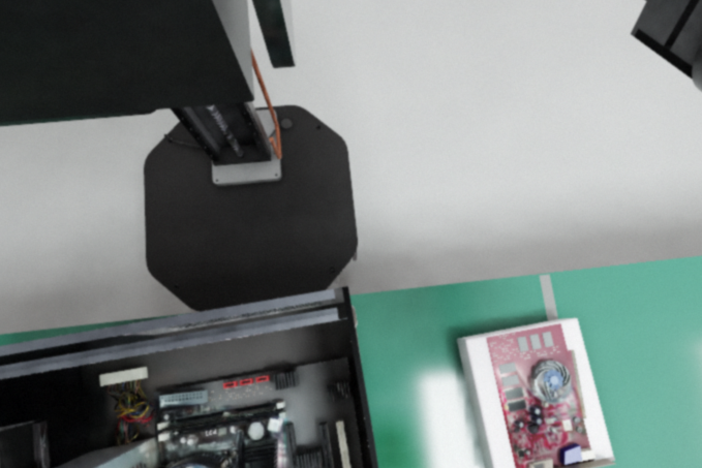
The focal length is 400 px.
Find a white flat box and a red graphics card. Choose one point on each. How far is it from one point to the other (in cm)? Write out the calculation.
White flat box: at (470, 361), depth ≈ 48.6 cm
Red graphics card: at (555, 446), depth ≈ 47.0 cm
Gap in the image plane ≈ 13.8 cm
Depth gap = 48.6 - 47.0 = 1.6 cm
Distance = sqrt(gap in the image plane^2 + depth gap^2) = sqrt(13.8^2 + 1.6^2) = 13.9 cm
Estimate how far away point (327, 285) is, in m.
0.974
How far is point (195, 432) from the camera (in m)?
0.478
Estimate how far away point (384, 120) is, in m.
1.389
